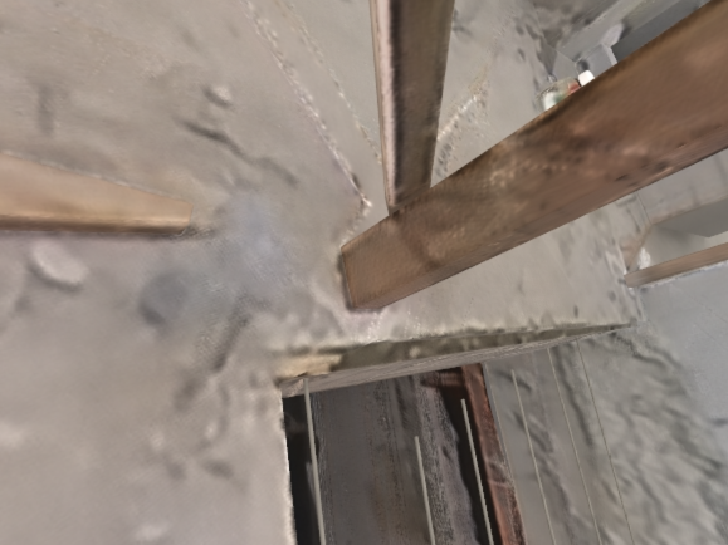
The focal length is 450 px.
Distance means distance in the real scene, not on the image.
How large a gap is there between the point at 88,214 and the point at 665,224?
1.440 meters

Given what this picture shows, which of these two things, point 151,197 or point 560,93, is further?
point 560,93

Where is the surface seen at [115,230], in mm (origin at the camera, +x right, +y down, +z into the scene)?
(-202, -34, 366)

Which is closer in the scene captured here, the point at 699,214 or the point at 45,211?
the point at 45,211

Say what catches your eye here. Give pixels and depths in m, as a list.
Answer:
- brown wood offcut (4,182): 0.311 m

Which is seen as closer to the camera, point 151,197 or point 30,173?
point 30,173

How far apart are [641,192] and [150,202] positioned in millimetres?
1324

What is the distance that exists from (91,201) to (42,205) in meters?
0.031

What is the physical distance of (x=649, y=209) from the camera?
1.267 m

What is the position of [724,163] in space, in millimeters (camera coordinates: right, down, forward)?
(904, -272, 1145)

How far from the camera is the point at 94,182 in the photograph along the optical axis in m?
0.348

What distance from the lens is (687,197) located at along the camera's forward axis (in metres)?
1.205

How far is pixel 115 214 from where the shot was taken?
350 millimetres

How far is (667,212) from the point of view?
123.9cm

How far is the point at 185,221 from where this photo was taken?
385 mm

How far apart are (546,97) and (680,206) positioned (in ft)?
1.744

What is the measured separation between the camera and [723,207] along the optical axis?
1265 millimetres

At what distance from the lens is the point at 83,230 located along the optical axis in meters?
0.353
